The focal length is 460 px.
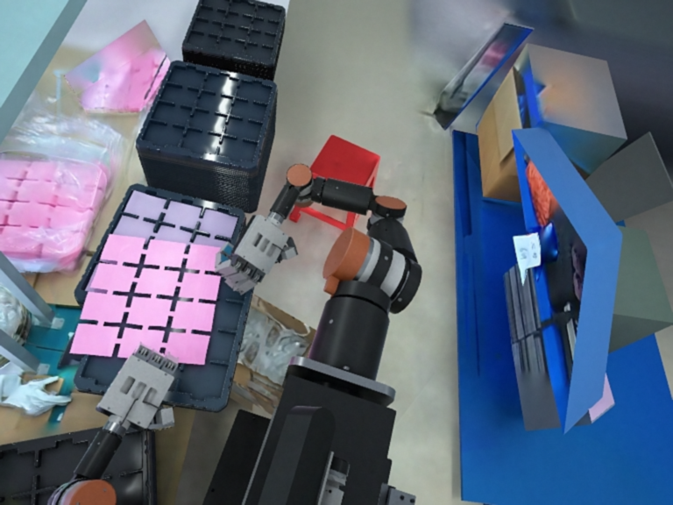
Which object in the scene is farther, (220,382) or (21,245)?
(21,245)

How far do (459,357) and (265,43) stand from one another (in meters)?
1.60

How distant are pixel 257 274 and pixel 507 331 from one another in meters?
1.57

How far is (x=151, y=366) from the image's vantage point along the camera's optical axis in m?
0.95

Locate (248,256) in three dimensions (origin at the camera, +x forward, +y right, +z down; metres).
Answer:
(1.105, -0.211, 0.009)

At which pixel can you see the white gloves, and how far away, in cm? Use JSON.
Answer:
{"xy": [10, 386], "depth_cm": 112.1}

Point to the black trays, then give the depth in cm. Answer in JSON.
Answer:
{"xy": [213, 194], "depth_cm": 144.8}

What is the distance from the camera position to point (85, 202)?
4.392 feet

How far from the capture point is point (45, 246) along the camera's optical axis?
1249 mm

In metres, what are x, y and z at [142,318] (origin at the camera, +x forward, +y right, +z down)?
(1.130, -0.475, 0.162)

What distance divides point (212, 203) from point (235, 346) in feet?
1.49

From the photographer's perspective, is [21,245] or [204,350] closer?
[204,350]

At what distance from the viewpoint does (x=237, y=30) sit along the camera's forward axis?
6.025 feet

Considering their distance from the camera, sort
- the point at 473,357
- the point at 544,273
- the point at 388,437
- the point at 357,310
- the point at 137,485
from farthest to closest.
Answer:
the point at 473,357, the point at 544,273, the point at 137,485, the point at 357,310, the point at 388,437

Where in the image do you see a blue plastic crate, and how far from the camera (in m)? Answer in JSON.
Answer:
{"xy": [563, 267], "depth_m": 1.555}

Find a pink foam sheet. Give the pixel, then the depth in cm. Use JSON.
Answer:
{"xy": [194, 288], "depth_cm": 119.2}

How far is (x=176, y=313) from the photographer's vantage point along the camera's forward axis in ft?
3.78

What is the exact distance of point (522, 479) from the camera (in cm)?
193.0

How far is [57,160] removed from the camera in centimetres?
139.3

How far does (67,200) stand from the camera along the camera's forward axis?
1.33 meters

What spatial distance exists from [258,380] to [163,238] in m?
0.63
